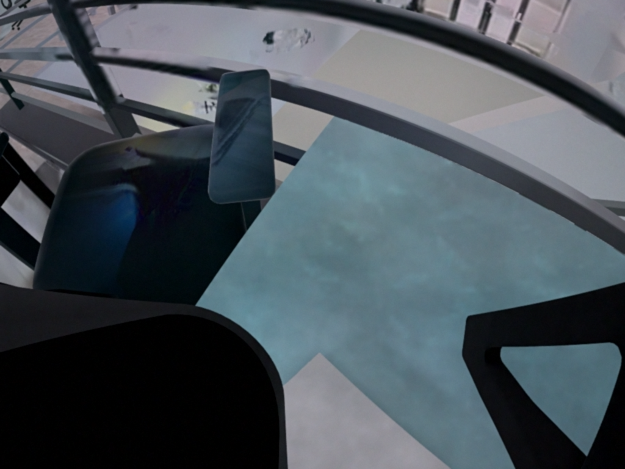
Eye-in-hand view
- sensor-to-point at (545, 466) distance: 2 inches.
- the point at (162, 178) distance from lens: 25 inches.
- more remote of the point at (527, 437) and the point at (75, 259): The point at (75, 259).
- the point at (249, 85) z-depth: 18 inches.
